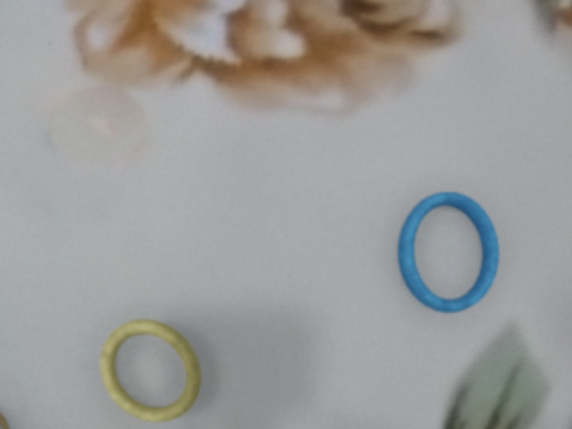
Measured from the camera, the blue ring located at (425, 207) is 6 inches away.
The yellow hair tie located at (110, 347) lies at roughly 5 inches from the camera.
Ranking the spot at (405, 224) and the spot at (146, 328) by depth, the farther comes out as the spot at (405, 224).
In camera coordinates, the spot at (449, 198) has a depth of 6 inches.
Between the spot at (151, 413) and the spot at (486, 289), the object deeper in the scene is the spot at (486, 289).
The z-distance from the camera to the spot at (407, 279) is 6 inches.
